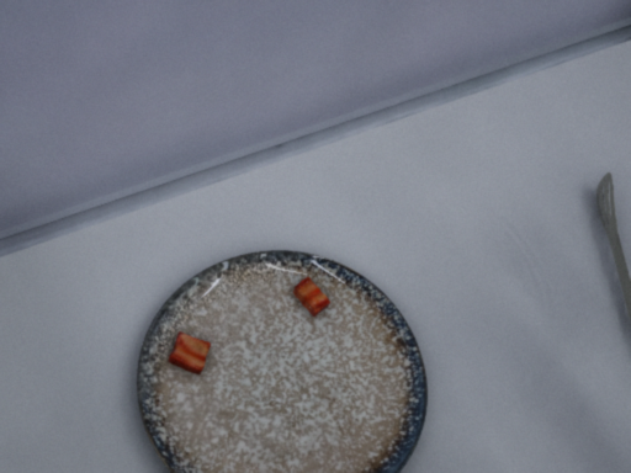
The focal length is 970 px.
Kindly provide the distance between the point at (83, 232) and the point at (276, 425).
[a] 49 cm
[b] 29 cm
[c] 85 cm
b
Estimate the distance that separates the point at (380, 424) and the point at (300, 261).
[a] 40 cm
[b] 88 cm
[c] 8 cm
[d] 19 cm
d
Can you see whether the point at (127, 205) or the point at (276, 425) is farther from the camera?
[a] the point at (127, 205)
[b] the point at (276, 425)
a
